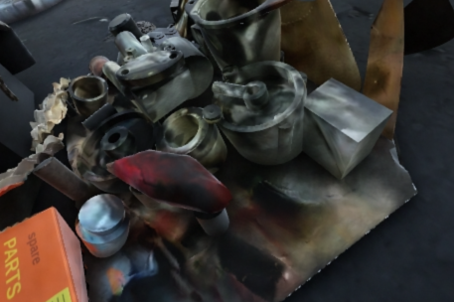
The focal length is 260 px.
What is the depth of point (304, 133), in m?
0.167
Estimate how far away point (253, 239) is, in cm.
15.0
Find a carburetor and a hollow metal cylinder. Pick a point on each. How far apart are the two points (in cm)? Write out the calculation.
Carburetor: at (175, 64), depth ≈ 17.3 cm
Hollow metal cylinder: at (241, 35), depth ≈ 16.5 cm
Difference in the image plane ≈ 4.7 cm
Depth difference = 17.3 − 16.5 = 0.8 cm
Straight-line distance = √(difference in the image plane² + depth difference²) = √(4.7² + 0.8²) = 4.8 cm
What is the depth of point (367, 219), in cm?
14.9
